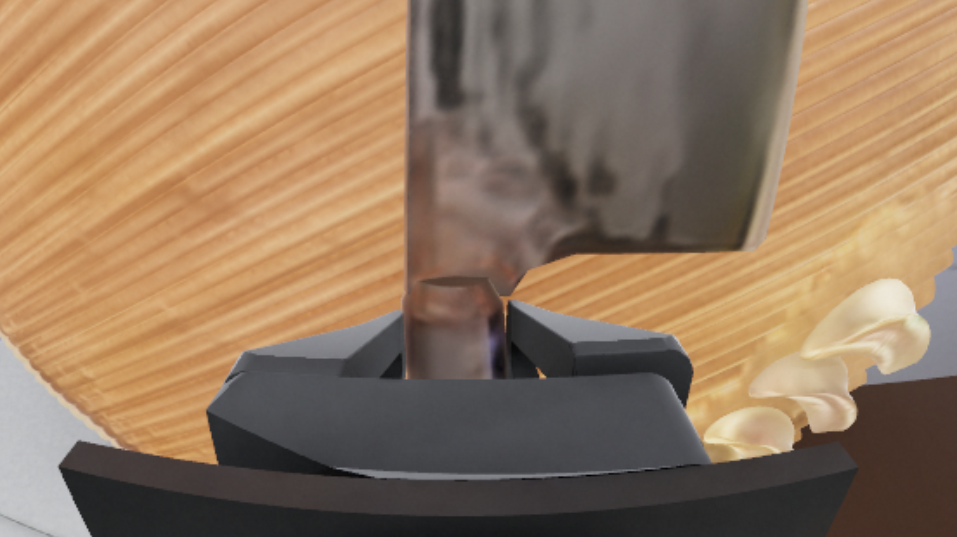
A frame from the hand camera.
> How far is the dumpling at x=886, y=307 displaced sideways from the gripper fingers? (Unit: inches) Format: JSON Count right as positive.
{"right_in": 6.3}
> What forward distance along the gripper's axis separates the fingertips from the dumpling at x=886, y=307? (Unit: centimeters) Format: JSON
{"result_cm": 1.0}
